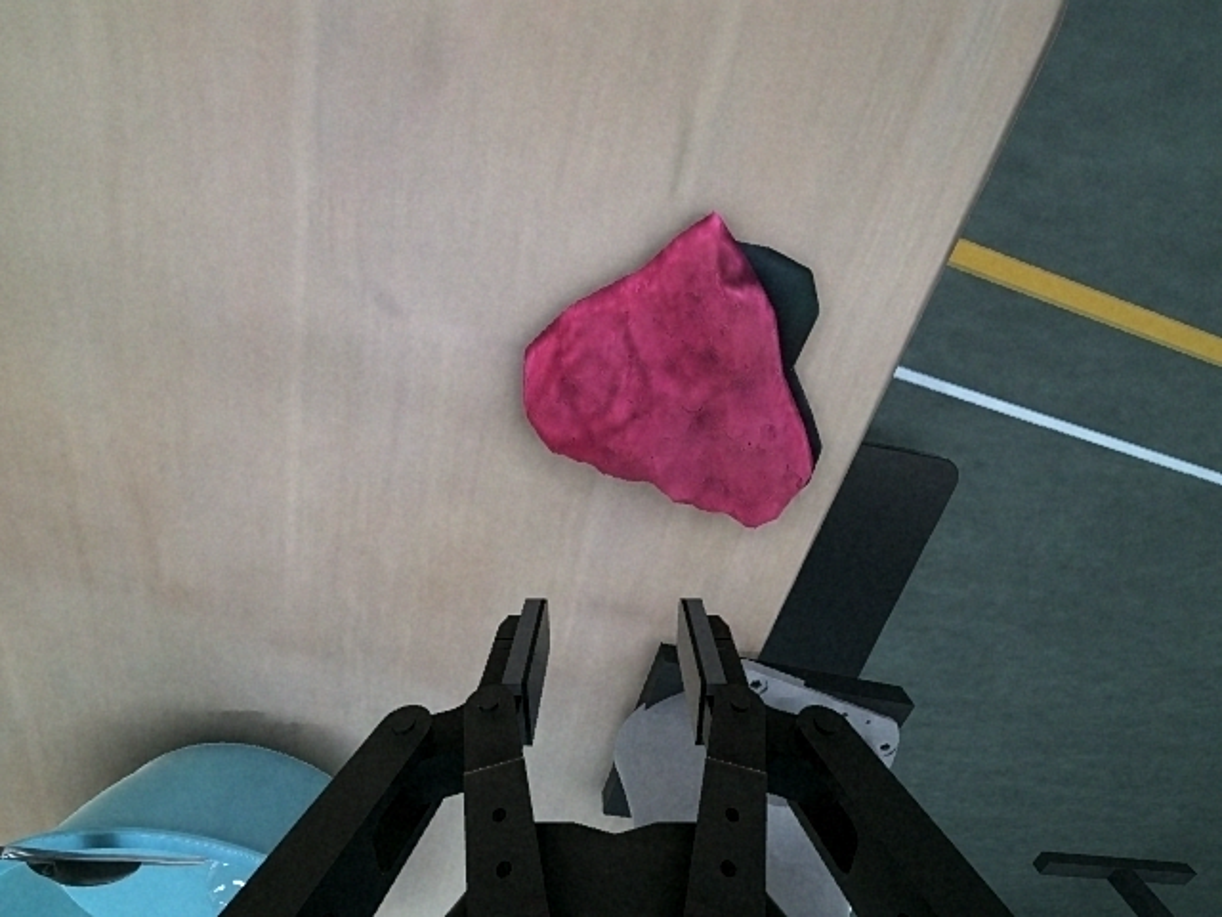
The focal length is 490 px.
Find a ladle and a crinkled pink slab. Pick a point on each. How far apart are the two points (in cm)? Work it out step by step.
Ladle: pixel (63, 874), depth ≈ 26.3 cm
Crinkled pink slab: pixel (695, 331), depth ≈ 25.7 cm
Gap across the image ≈ 44.1 cm
Depth gap = 26.3 − 25.7 = 0.6 cm
Distance = √(gap across the image² + depth gap²) = √(44.1² + 0.6²) = 44.1 cm
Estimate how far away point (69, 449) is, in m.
0.292
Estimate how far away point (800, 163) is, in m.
0.252
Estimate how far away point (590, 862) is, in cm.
8.8
